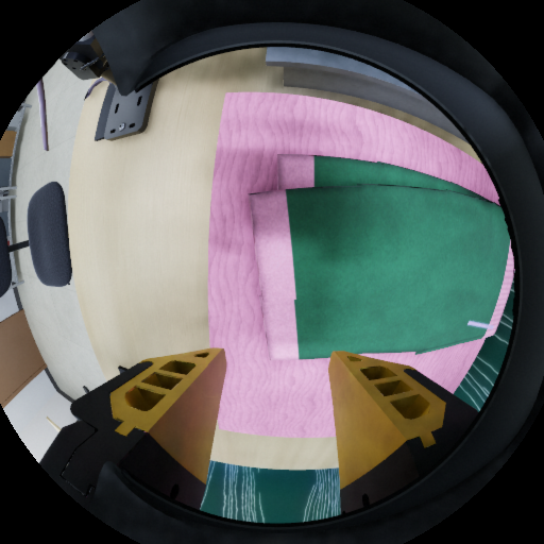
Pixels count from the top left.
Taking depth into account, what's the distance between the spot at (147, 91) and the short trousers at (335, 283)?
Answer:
approx. 11.7 inches
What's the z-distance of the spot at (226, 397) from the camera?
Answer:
approx. 7.6 inches
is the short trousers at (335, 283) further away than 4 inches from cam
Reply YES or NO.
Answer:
YES
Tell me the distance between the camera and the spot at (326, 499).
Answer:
approx. 12.2 inches
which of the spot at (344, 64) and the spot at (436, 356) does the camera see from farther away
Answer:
the spot at (436, 356)
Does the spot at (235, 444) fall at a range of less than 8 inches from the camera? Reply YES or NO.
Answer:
NO
